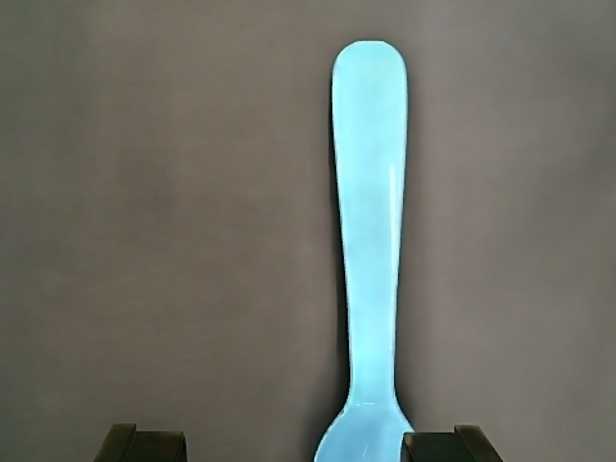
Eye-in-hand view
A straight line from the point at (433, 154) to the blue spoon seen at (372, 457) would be 92mm long.
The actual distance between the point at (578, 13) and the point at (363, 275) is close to 102mm.
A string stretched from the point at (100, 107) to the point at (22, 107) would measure 26mm.
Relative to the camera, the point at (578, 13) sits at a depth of 161mm.
